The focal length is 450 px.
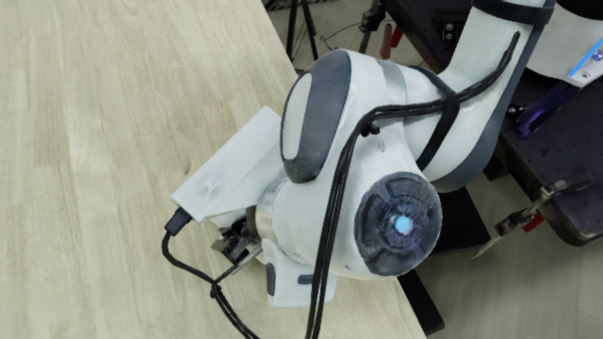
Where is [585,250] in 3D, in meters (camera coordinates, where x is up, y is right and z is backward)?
(-0.271, 0.944, -1.497)

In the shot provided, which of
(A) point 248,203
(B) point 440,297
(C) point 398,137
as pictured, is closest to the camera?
(C) point 398,137

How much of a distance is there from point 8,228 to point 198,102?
33.0 centimetres

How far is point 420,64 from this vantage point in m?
1.88

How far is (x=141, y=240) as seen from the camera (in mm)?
618

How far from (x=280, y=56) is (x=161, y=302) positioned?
1.589ft

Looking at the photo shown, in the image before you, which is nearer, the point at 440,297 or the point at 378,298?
the point at 378,298

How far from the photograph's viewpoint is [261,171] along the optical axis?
1.440ft

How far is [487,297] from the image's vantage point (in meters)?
1.37

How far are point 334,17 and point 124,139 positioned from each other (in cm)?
148.8

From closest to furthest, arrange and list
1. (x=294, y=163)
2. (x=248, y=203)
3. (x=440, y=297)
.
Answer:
(x=294, y=163), (x=248, y=203), (x=440, y=297)

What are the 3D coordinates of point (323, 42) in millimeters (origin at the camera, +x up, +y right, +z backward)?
(531, 93, -1888)

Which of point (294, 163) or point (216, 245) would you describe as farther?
point (216, 245)

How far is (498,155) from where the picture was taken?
28.28 inches

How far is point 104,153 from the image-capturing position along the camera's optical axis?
0.68 meters

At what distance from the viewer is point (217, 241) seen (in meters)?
0.54

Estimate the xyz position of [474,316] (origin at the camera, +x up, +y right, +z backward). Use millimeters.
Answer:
(-436, 511, -1331)

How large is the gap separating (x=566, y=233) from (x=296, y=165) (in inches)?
19.37

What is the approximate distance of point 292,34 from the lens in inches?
61.22

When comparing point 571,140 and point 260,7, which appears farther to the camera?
point 260,7

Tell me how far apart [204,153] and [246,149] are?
0.938ft

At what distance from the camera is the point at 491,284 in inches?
54.80

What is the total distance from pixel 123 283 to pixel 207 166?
0.856 ft
